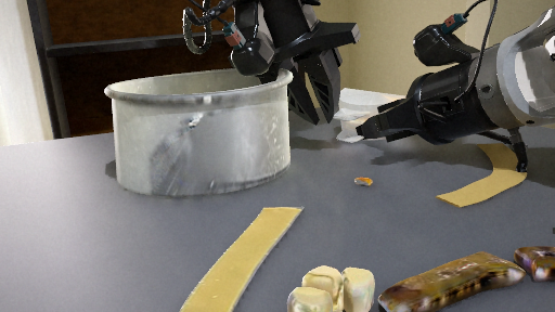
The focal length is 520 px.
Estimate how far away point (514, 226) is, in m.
0.353
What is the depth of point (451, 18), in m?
0.488
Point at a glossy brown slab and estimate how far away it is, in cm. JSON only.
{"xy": [437, 297], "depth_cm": 25.7}
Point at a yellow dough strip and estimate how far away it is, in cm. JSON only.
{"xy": [247, 259], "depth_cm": 32.1}
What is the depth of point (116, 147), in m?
0.484
